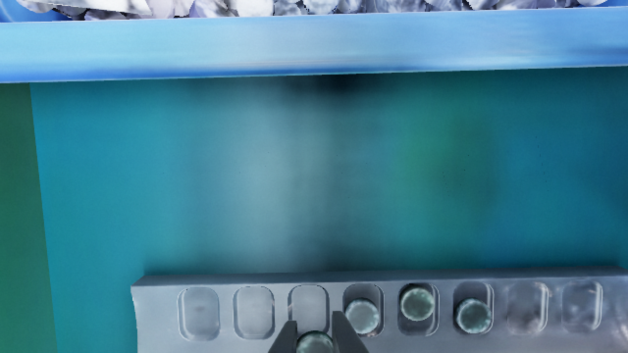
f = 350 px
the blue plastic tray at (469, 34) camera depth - 9.6 cm
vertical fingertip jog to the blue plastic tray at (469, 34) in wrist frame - 8.5 cm up
